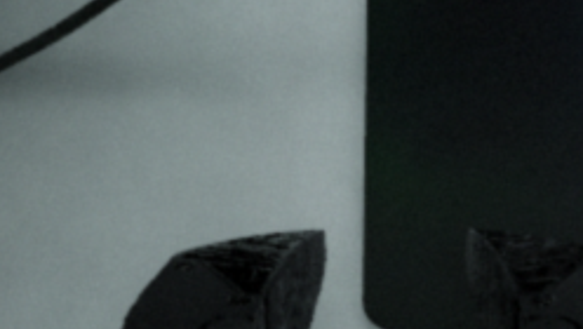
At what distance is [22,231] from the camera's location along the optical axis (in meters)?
0.232

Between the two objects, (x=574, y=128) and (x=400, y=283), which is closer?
(x=400, y=283)

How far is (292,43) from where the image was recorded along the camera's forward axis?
27.9 cm

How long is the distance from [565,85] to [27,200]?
0.199 metres

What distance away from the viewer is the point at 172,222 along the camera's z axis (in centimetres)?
23.5

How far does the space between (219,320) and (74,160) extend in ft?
0.451

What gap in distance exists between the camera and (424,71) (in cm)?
27.2

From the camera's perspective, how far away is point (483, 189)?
24.4 cm

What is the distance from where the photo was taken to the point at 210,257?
15.9 cm

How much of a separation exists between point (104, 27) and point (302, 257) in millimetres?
150

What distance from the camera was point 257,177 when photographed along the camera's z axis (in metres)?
0.246

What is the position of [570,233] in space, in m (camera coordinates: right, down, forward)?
(0.097, 0.024, 0.235)

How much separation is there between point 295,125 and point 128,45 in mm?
69

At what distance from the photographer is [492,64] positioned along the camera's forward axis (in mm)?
275

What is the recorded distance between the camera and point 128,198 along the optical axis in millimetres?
239

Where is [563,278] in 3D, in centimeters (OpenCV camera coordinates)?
(5.4, 2.3, 13.4)

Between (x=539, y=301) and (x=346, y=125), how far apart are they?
0.145 m

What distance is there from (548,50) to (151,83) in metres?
0.156

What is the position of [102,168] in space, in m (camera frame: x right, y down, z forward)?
(-0.061, 0.002, 0.245)
